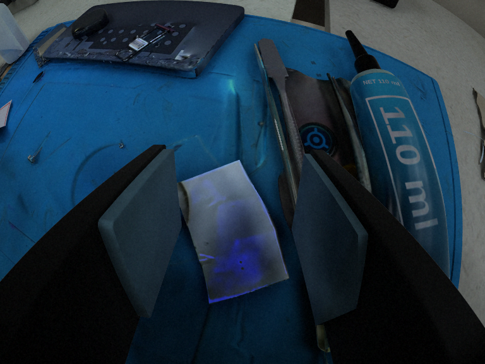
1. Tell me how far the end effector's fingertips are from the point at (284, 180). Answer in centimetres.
2.6
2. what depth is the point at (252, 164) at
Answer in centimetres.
9.5
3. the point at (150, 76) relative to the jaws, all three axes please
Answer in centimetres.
5.0 left, then 3.9 up, then 6.4 forward
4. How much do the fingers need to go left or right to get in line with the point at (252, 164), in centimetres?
0.6 right
